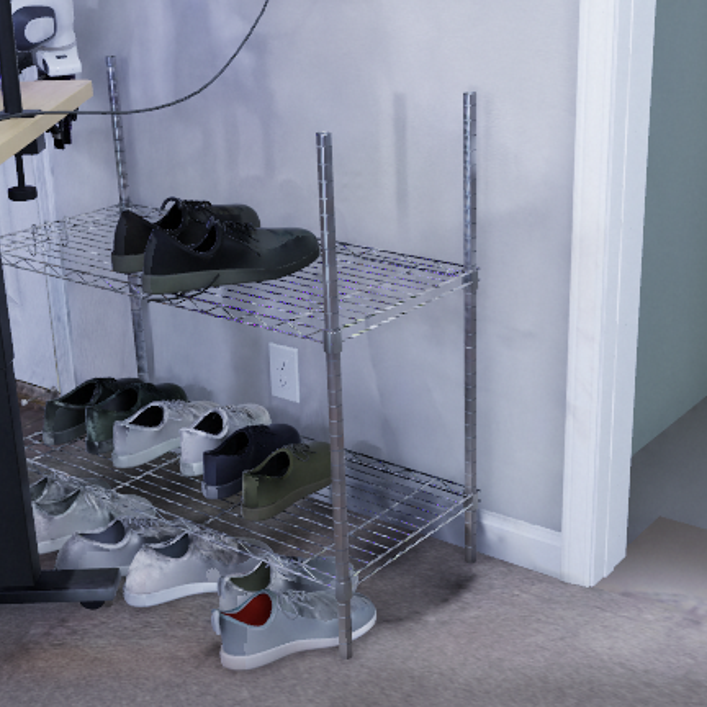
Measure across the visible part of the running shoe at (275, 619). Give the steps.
True size ≈ 11.5 cm
Edges: (267, 589), (286, 656)
Size in the image = √((286 - 267)² + (656 - 589)²) = 70 px
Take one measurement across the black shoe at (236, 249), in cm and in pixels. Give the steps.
True size ≈ 30.1 cm
Edges: (144, 268), (314, 234)
Size in the image = √((314 - 144)² + (268 - 234)²) = 173 px
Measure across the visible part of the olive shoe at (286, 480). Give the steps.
True size ≈ 10.0 cm
Edges: (271, 454), (297, 500)
Size in the image = √((297 - 271)² + (500 - 454)²) = 53 px
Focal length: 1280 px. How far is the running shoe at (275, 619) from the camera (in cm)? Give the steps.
Depth = focal length · true size / size in the image = 1280 · 11.5 / 70 = 210.3 cm
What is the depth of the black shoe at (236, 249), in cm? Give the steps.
Depth = focal length · true size / size in the image = 1280 · 30.1 / 173 = 222.7 cm
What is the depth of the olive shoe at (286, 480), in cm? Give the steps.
Depth = focal length · true size / size in the image = 1280 · 10.0 / 53 = 241.5 cm
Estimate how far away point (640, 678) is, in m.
2.074
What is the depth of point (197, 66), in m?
2.544
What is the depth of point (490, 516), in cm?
243.1
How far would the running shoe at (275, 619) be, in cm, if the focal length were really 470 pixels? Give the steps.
Depth = focal length · true size / size in the image = 470 · 11.5 / 70 = 77.2 cm
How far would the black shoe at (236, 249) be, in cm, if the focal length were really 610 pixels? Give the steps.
Depth = focal length · true size / size in the image = 610 · 30.1 / 173 = 106.1 cm
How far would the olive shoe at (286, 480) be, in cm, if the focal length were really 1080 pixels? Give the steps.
Depth = focal length · true size / size in the image = 1080 · 10.0 / 53 = 203.8 cm
